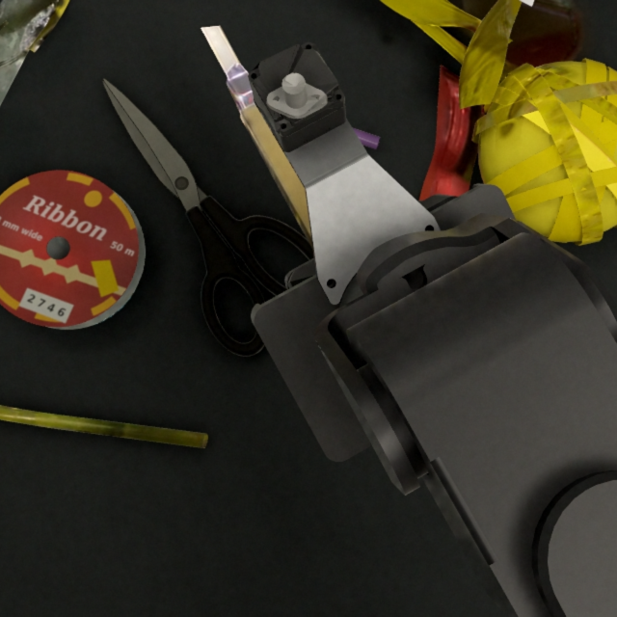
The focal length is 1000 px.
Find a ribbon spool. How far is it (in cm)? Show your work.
Position in the image: (60, 267)
Edge pixels: (26, 320), (97, 179)
Apparent size = √((97 - 26)² + (320 - 179)²) = 158 px
Real size ≈ 7.8 cm
Distance = focal length · real size / apparent size = 1000 · 7.8 / 158 = 49.4 cm
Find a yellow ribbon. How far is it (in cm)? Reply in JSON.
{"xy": [461, 51], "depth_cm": 50.7}
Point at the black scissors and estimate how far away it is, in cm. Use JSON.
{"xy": [210, 244], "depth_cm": 51.7}
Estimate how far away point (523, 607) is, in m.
0.247
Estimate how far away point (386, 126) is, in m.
0.537
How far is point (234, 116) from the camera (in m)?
0.537
